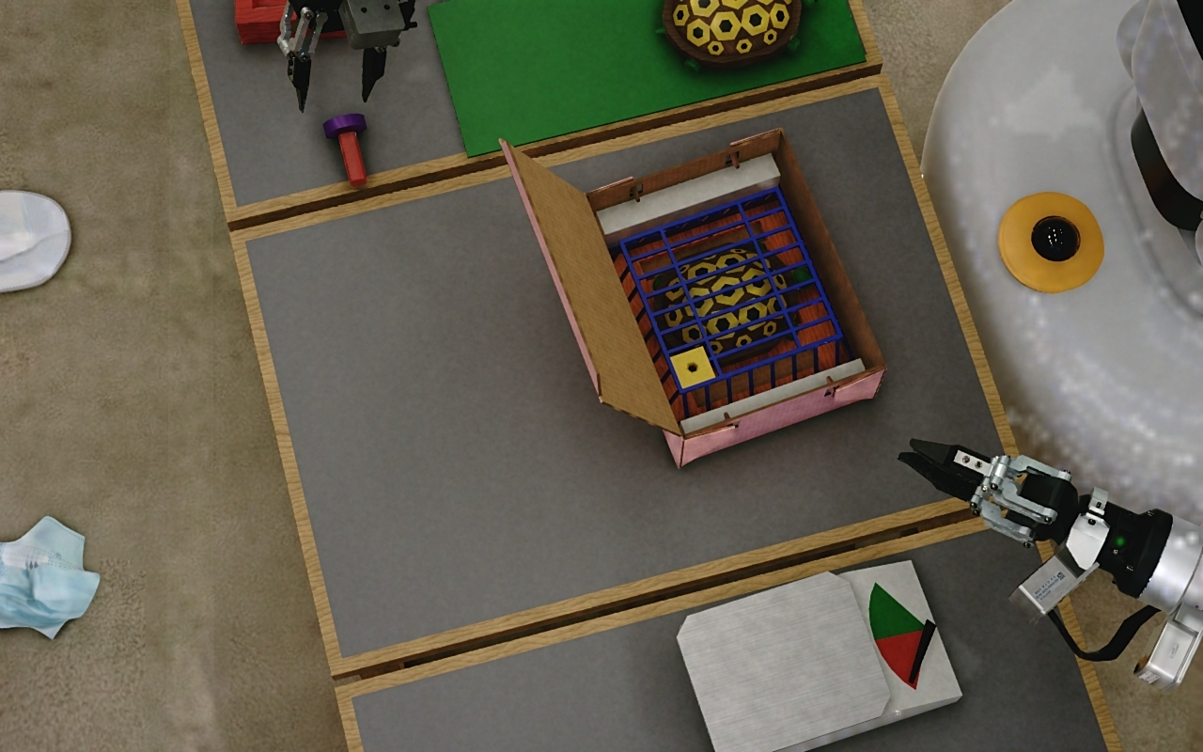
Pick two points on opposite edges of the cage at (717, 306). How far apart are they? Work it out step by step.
Real span ≈ 15.8 cm
Endpoints: (645, 336), (815, 268)
Apparent span = √((815 - 645)² + (336 - 268)²) = 183 px
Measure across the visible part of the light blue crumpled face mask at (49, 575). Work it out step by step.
Real span ≈ 11.9 cm
Endpoints: (49, 517), (49, 637)
Apparent span = 637 - 517 = 120 px
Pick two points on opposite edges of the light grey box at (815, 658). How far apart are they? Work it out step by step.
Real span ≈ 13.4 cm
Endpoints: (791, 582), (842, 738)
Apparent span = √((842 - 791)² + (738 - 582)²) = 164 px
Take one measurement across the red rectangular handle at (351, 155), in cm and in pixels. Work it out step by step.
Real span ≈ 5.0 cm
Endpoints: (346, 131), (359, 186)
Apparent span = √((359 - 346)² + (186 - 131)²) = 57 px
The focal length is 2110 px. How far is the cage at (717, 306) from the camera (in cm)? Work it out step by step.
Depth = focal length × real span / apparent span = 2110 × 15.8 / 183 = 182.2 cm
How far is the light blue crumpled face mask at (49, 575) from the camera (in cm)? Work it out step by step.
Depth = focal length × real span / apparent span = 2110 × 11.9 / 120 = 209.2 cm
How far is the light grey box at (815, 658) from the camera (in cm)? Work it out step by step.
Depth = focal length × real span / apparent span = 2110 × 13.4 / 164 = 172.4 cm
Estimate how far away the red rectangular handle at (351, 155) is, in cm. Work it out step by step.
Depth = focal length × real span / apparent span = 2110 × 5.0 / 57 = 185.1 cm
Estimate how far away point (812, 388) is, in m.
1.798
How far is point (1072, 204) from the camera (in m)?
1.886
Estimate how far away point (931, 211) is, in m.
1.907
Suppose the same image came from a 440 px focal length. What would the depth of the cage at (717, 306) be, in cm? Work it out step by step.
Depth = focal length × real span / apparent span = 440 × 15.8 / 183 = 38.0 cm
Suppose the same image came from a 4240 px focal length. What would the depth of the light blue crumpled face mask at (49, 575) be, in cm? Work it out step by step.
Depth = focal length × real span / apparent span = 4240 × 11.9 / 120 = 420.5 cm
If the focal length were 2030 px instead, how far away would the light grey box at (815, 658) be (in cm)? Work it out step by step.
Depth = focal length × real span / apparent span = 2030 × 13.4 / 164 = 165.9 cm
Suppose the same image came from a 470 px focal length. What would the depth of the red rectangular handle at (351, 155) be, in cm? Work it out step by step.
Depth = focal length × real span / apparent span = 470 × 5.0 / 57 = 41.2 cm
